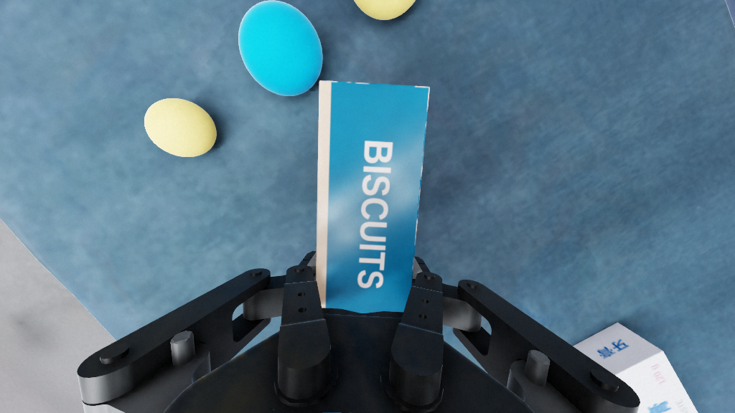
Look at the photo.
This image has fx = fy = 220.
Estimate depth: the yellow ball at (174, 130). [m] Leave out the unit.
=> 0.176
i need the depth for the blue ball at (273, 35)
[m] Leave out the unit.
=> 0.150
If I'm looking through this camera, how far away is pixel (98, 197)? [m] Leave out the unit.
=> 0.234
Kindly provide the distance between the blue ball at (273, 35) and the yellow ball at (174, 130). [m] Leave out the unit.
=> 0.108
Give me the depth of pixel (238, 87). [m] Leave out the unit.
=> 0.212
Work out how far pixel (98, 197) is from pixel (238, 87). [m] Leave out the unit.
=> 0.191
